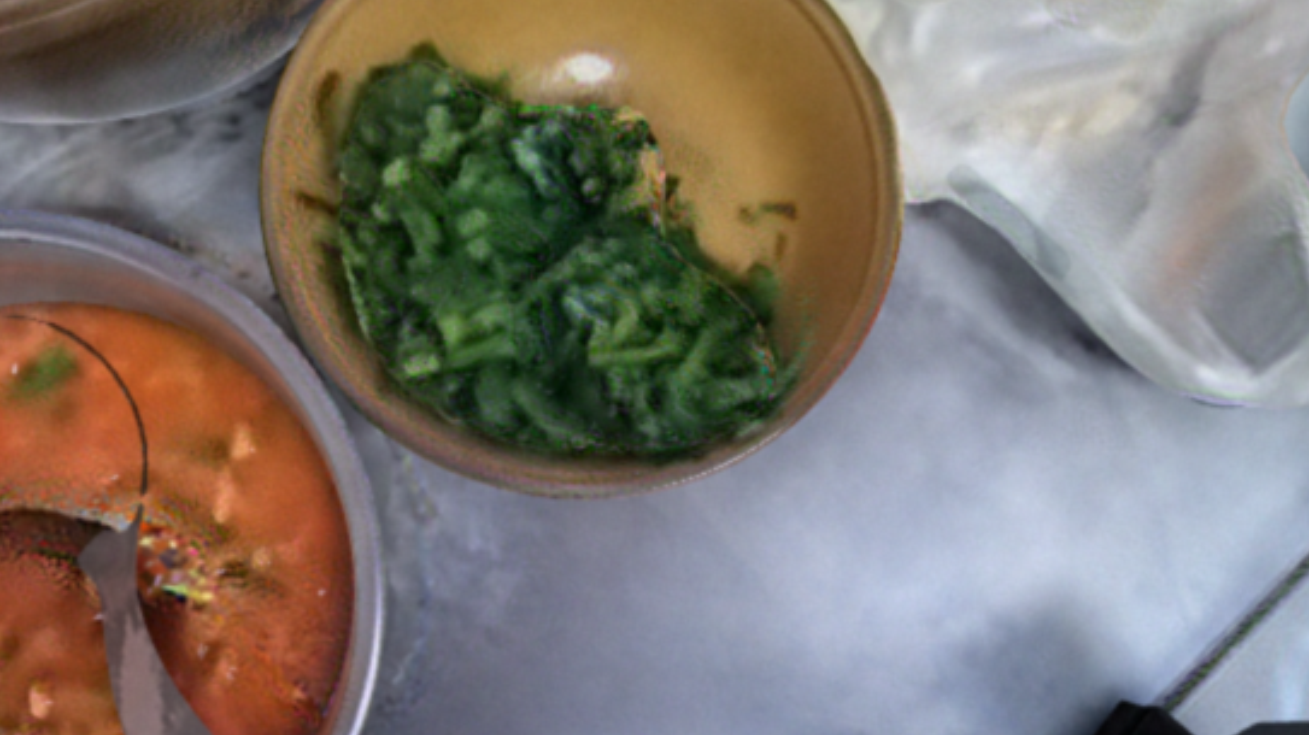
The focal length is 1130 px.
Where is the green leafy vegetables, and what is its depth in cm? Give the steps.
Location: (608, 372)
Opposite edges: (596, 335), (623, 407)
Apparent size = √((623 − 596)² + (407 − 335)²) = 77 px
Actual size ≈ 2.3 cm
Depth = focal length × actual size / apparent size = 1130 × 2.3 / 77 = 33.8 cm
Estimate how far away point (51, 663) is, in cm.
36.1
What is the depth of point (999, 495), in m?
0.411
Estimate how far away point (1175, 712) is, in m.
0.410
